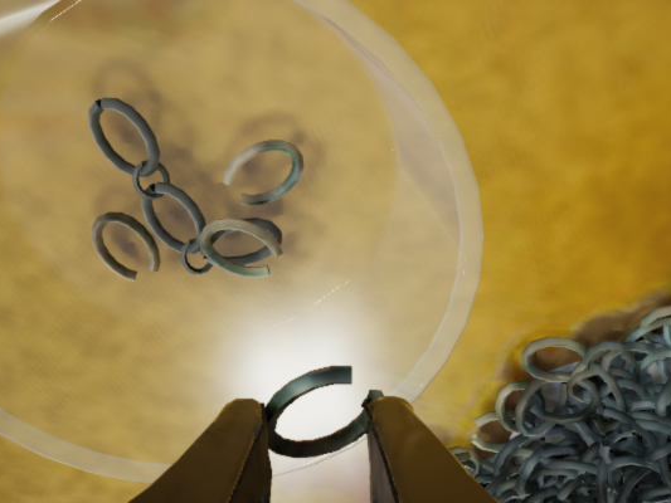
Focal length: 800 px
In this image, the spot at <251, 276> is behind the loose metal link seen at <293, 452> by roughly 0.072 m.
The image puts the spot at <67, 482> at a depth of 0.238 m.
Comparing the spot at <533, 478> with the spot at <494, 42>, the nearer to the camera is the spot at <494, 42>.
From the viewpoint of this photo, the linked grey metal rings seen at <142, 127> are 0.171 m away.
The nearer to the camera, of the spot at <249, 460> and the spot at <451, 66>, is the spot at <249, 460>.
